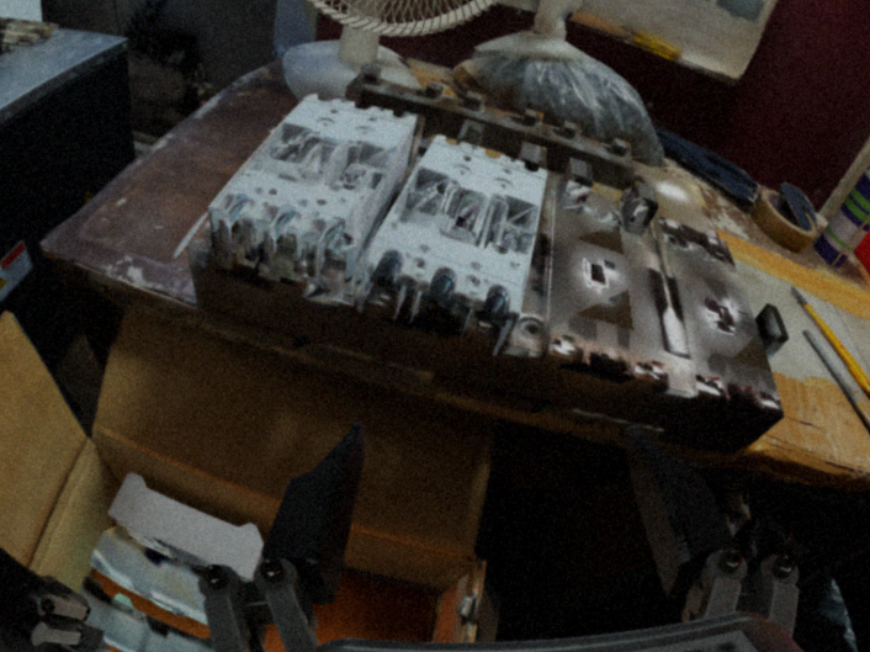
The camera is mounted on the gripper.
- jaw tips to the surface at (94, 514) forward along the gripper's pointing direction: 85 millimetres
- end-effector offset to the surface at (90, 504): 324 millimetres left, 180 millimetres down and 83 millimetres forward
- the surface at (479, 455) depth along approach from the jaw tips: 143 millimetres
- the surface at (94, 514) side relative to gripper (left/right): Left
- the surface at (479, 455) offset from gripper (L/R): 4 millimetres left
